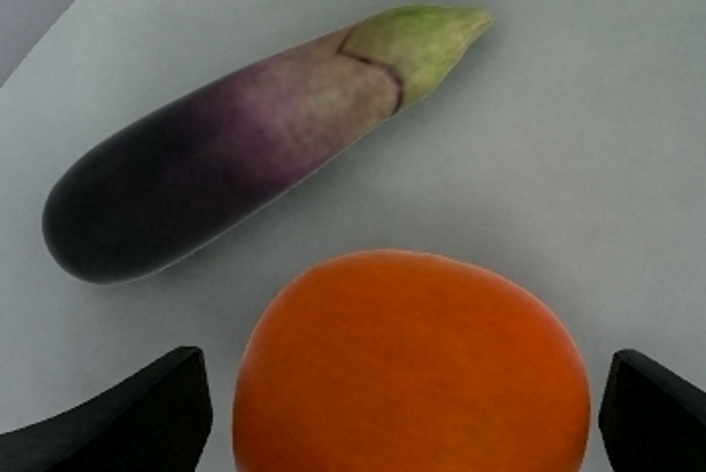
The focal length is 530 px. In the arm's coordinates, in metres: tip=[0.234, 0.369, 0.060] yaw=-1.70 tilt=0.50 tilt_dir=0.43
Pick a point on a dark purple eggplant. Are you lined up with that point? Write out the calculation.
Dark purple eggplant: at (112, 200)
Spot straight below the gripper: (441, 366)
Error right in the picture ≈ -0.087 m
Error up in the picture ≈ 0.044 m
Picture right, in the arm's axes = (cos(yaw), sin(yaw)) = (cos(-1.70), sin(-1.70)) = (-0.129, -0.992)
Picture up, in the arm's axes = (-sin(yaw), cos(yaw)) = (0.992, -0.129)
Move = error right × picture right + error up × picture up = -0.087 × (-0.129, -0.992) + 0.044 × (0.992, -0.129) = (0.055, 0.081) m
Goal = tip + move = (0.234, 0.369) + (0.055, 0.081) = (0.289, 0.450) m
Distance to move = √(0.055² + 0.081²) = 0.098 m
Lined up (within 0.02 m)? 0.098 ≥ 0.02, so no
